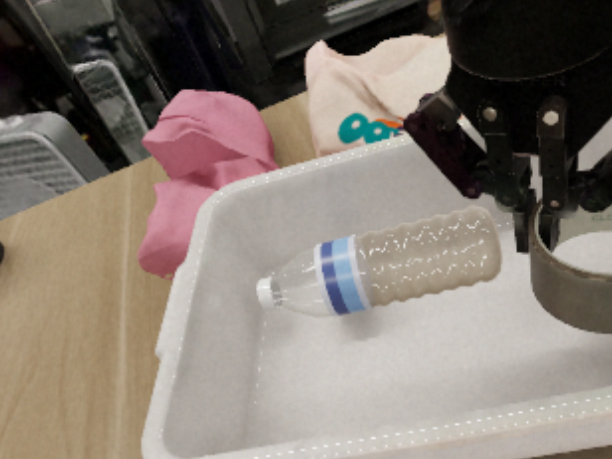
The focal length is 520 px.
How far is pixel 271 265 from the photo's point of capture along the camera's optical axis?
506mm

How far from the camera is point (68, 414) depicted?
474 millimetres

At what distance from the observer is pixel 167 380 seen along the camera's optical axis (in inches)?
12.80

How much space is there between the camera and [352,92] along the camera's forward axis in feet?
1.818

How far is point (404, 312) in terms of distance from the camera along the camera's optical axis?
0.418 metres

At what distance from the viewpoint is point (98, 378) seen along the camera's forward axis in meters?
0.495

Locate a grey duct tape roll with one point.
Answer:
(573, 299)

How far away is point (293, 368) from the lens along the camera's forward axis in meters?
0.417

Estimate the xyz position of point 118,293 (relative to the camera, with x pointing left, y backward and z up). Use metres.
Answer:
(0.195, -0.584, -0.078)

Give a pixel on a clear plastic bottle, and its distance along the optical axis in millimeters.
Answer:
(418, 263), 385 millimeters

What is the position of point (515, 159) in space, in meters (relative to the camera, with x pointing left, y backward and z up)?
(-0.109, -0.262, 0.032)

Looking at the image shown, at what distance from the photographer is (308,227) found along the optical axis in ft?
1.570
